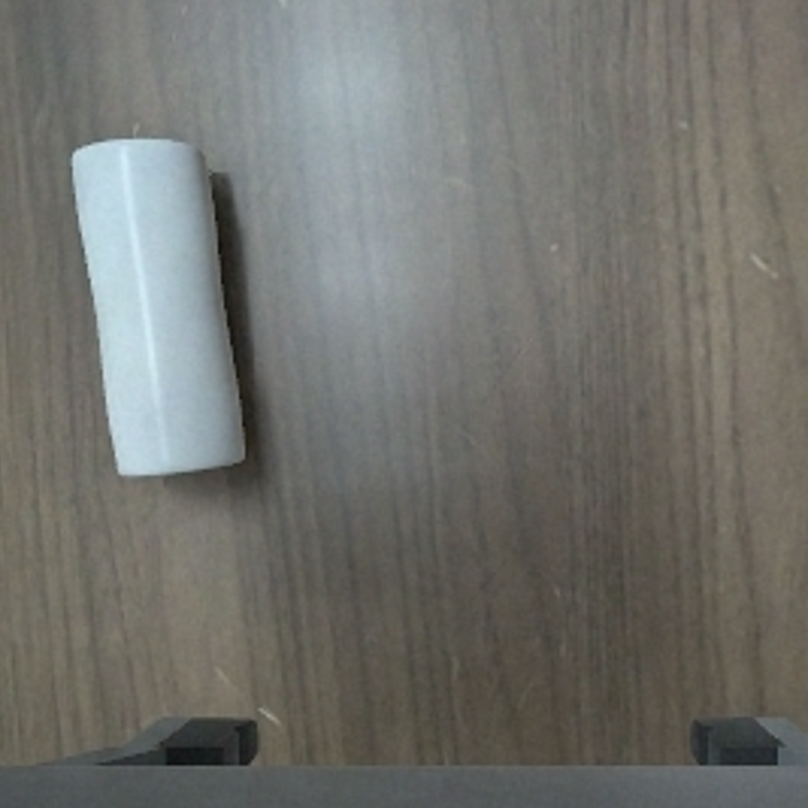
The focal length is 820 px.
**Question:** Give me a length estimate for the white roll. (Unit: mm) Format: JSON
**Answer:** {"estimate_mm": 78}

